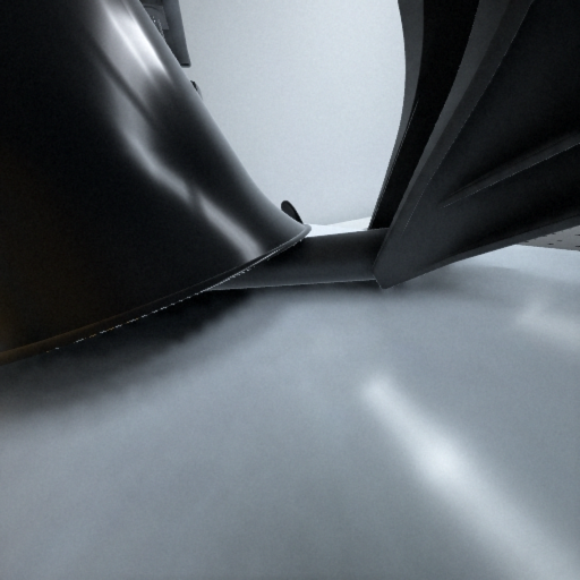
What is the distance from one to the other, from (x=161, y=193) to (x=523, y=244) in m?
0.559

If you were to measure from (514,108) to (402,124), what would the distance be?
0.047 meters

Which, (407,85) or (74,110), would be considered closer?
(74,110)

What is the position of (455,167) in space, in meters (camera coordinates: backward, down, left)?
(-0.062, -0.041, -0.055)

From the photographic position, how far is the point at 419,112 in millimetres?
82

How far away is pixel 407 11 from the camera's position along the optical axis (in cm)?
8.0

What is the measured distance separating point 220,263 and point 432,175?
0.077 meters

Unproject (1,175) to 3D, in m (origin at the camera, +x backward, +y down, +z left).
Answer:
(-0.049, -0.030, 0.075)

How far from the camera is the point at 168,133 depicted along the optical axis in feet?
0.215

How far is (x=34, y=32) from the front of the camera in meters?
0.047

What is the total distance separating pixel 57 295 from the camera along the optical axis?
5.2 cm

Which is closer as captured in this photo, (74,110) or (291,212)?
(74,110)

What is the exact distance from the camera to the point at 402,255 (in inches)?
3.09

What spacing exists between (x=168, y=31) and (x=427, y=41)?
1.141 feet

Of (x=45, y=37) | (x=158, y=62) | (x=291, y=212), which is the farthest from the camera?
(x=291, y=212)

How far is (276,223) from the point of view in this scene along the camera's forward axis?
89 mm

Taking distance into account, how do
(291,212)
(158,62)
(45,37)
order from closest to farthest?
(45,37)
(158,62)
(291,212)

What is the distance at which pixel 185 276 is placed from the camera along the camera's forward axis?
59mm

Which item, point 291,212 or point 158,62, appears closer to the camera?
point 158,62

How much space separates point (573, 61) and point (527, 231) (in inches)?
1.66

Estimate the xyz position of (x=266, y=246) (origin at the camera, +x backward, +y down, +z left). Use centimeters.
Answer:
(-7.5, -1.8, 0.9)

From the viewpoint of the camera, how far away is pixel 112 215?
5.6 cm
